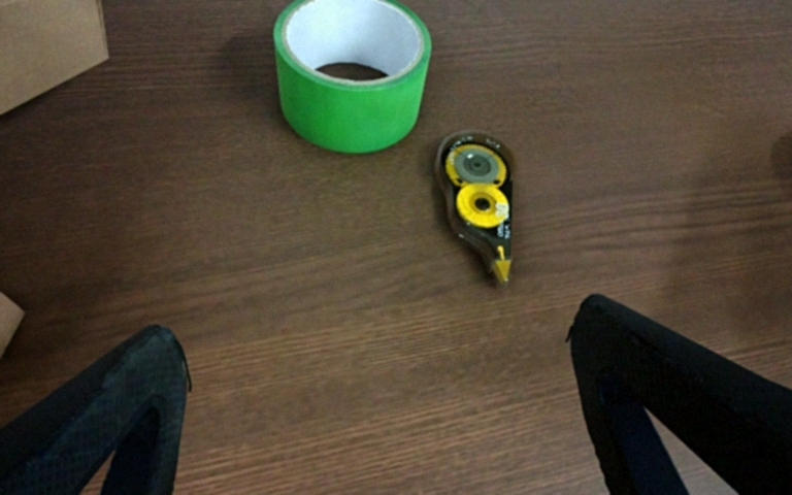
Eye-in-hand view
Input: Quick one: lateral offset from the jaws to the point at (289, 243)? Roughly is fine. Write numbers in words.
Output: left four centimetres
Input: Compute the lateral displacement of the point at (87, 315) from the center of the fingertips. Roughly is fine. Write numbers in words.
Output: left thirteen centimetres
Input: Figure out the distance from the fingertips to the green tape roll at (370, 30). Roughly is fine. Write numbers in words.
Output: twenty-eight centimetres
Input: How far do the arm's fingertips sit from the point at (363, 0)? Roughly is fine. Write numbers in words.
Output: twenty-seven centimetres
